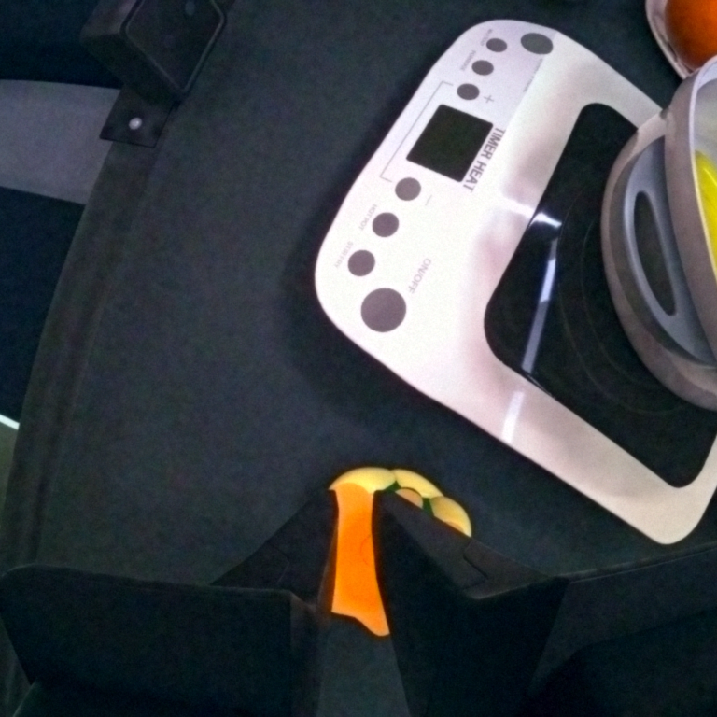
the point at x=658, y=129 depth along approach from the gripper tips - 1.3 cm
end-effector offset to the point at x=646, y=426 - Right by 10.7 cm / up by 0.7 cm / forward by 3.1 cm
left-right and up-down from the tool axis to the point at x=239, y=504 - Left by 3.7 cm / down by 3.0 cm
